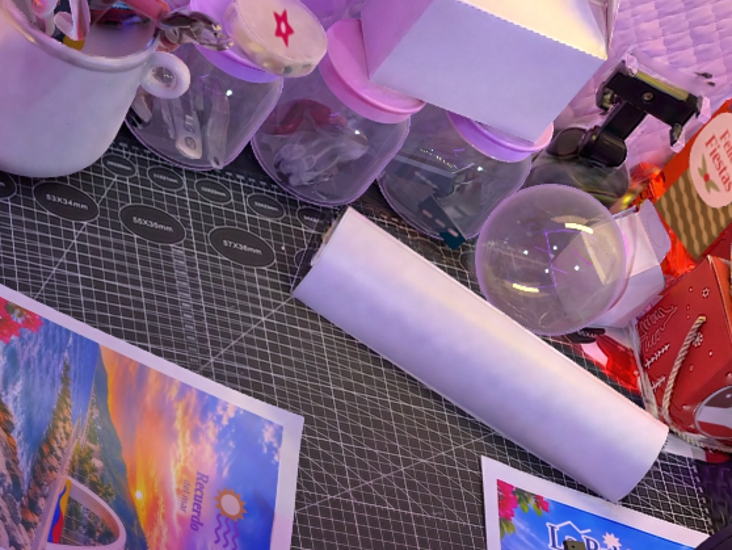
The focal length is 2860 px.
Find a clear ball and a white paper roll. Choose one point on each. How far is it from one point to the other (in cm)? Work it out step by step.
Clear ball: at (556, 273), depth ≈ 216.8 cm
White paper roll: at (533, 387), depth ≈ 214.1 cm
Offset across the image ≈ 8.6 cm
Depth offset = 216.8 − 214.1 = 2.7 cm
Distance = √(offset across the image² + depth offset²) = √(8.6² + 2.7²) = 9.0 cm
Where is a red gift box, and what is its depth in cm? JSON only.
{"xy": [701, 397], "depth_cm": 223.8}
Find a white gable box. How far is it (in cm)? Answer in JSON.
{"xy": [495, 3], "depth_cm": 211.6}
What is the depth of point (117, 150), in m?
2.110
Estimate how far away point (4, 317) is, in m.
1.871
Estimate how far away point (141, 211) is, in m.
2.083
